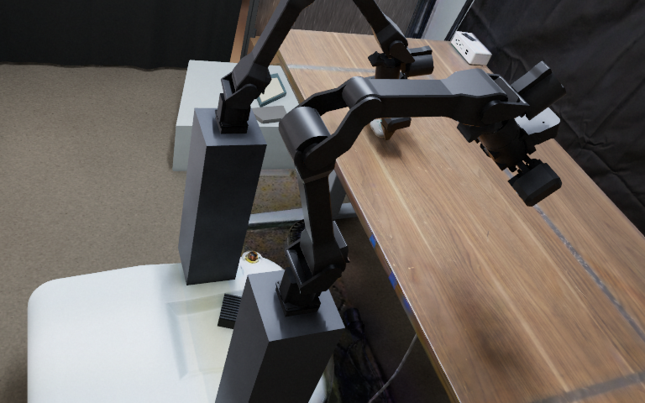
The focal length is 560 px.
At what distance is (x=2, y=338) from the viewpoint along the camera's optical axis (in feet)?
5.596

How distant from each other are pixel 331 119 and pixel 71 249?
1.150 meters

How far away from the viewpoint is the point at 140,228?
2.142 meters

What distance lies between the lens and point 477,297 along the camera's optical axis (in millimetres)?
1101

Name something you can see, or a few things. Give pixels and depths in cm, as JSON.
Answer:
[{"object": "white power strip box", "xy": [465, 40], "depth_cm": 187.5}]

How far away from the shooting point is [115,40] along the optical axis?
2.742m

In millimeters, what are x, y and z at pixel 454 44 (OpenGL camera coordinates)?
(455, 539, -1922)

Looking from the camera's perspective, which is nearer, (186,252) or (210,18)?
(186,252)

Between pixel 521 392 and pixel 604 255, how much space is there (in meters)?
0.501

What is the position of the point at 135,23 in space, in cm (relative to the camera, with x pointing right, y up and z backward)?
(-90.6, 86.6, -270.8)

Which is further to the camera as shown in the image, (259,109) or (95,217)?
(259,109)

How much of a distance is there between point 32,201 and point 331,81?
4.245 ft

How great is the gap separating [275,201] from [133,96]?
36.28 inches

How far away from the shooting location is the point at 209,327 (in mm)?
1518

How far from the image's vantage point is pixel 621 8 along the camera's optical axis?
1504mm

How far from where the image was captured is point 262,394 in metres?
1.050

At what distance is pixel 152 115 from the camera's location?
2.648 m

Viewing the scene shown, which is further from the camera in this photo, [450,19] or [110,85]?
[450,19]
